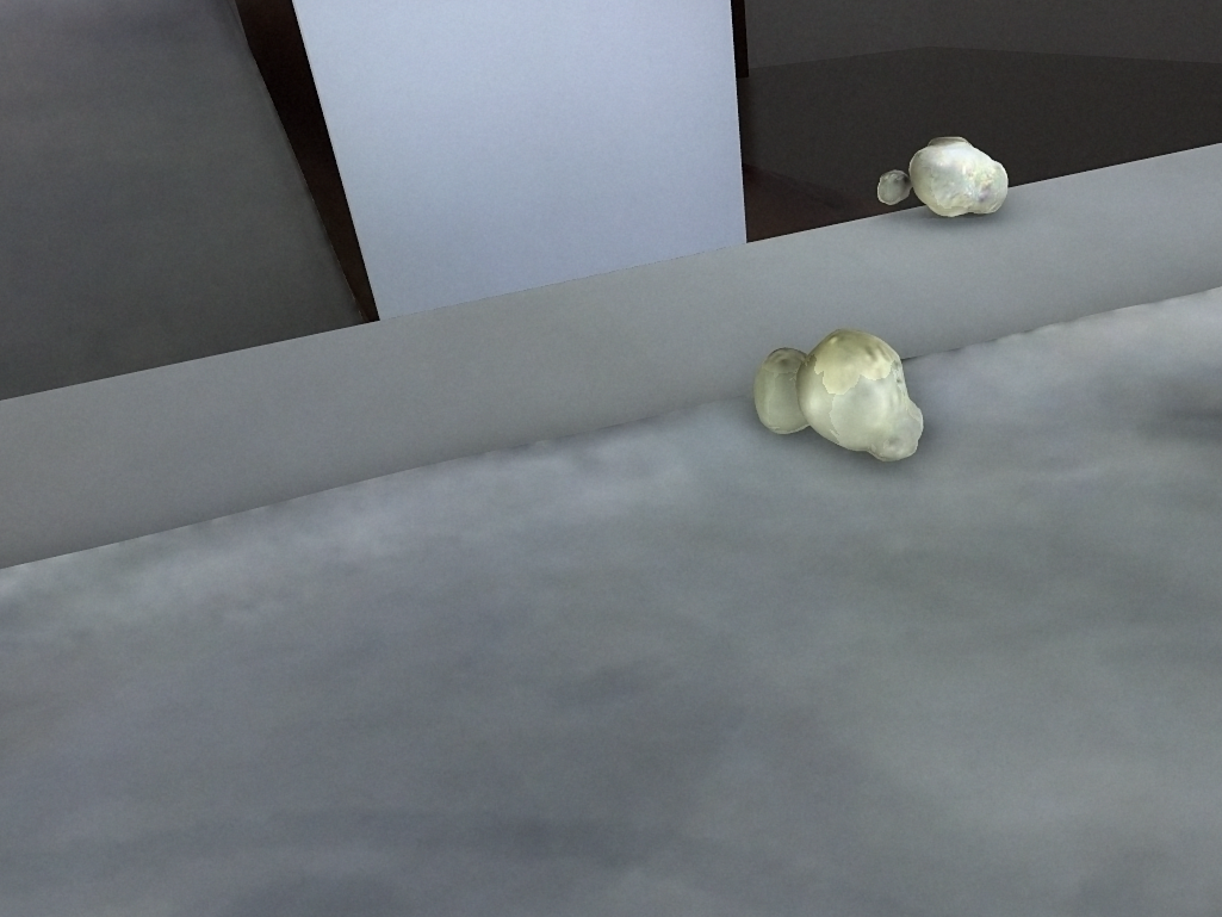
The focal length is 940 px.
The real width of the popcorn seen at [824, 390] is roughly 1.2 cm.
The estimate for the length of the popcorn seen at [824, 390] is 1.9 cm.
